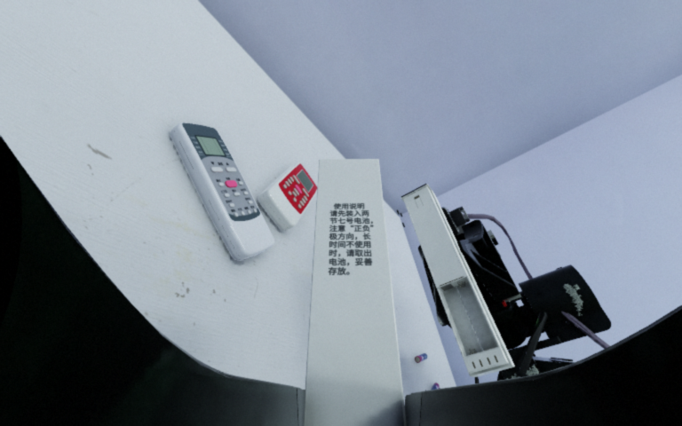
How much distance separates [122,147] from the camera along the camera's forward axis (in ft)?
0.741

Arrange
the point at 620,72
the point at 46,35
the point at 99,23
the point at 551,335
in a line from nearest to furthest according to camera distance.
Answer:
the point at 46,35 < the point at 99,23 < the point at 551,335 < the point at 620,72

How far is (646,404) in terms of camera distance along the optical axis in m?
0.020

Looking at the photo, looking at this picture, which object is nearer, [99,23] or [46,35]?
[46,35]

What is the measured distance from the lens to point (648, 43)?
638 millimetres

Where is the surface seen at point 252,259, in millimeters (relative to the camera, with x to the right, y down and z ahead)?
(-84, 44, 289)

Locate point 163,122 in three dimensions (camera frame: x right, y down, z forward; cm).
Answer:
(-15.9, -8.2, 27.4)

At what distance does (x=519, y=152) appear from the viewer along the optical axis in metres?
0.833

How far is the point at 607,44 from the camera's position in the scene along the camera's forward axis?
0.628 metres

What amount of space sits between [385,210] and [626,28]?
612mm

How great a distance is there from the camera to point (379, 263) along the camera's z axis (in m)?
0.106

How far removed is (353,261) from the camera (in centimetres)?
10.7

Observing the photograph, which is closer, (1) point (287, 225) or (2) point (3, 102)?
(2) point (3, 102)

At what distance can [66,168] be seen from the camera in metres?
0.187

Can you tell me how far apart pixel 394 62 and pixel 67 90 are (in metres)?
0.527

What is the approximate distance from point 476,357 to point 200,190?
0.247 metres

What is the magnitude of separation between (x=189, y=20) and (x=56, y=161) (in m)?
0.306

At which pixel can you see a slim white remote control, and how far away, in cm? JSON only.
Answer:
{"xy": [438, 240], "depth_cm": 24.3}
